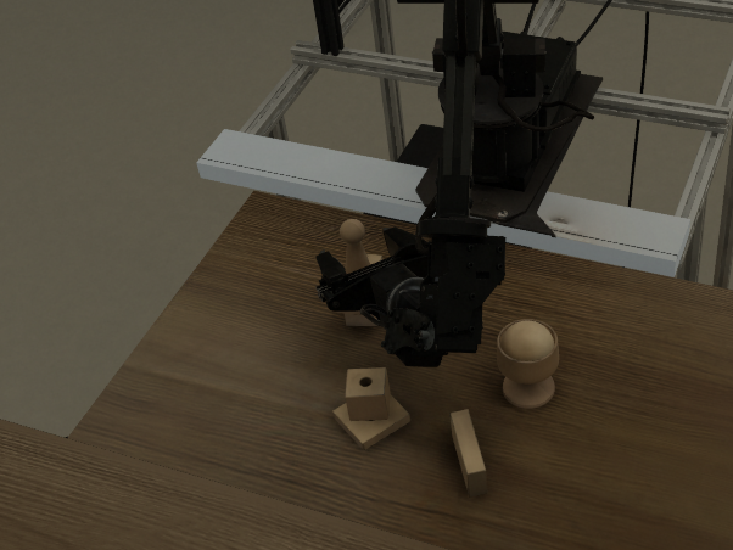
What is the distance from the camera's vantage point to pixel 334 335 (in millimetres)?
1014

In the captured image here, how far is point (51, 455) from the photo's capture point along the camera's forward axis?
0.780m

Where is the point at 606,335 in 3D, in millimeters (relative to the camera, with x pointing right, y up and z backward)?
(200, -50, -977)

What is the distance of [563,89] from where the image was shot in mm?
1192

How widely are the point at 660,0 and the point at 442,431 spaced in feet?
2.259

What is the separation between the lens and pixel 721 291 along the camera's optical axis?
0.998 m

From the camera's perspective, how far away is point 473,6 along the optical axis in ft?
2.682

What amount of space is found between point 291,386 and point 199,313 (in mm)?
128

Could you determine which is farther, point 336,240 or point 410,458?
point 336,240

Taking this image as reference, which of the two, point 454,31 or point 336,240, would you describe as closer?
point 454,31

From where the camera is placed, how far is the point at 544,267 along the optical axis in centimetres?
104.5

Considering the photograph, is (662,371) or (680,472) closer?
(680,472)

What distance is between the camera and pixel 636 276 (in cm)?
102.3

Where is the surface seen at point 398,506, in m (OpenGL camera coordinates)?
(0.024, -0.172, -0.878)

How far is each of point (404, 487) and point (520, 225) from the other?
31.9 centimetres

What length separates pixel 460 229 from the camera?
2.626 ft

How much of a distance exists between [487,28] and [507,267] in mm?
209
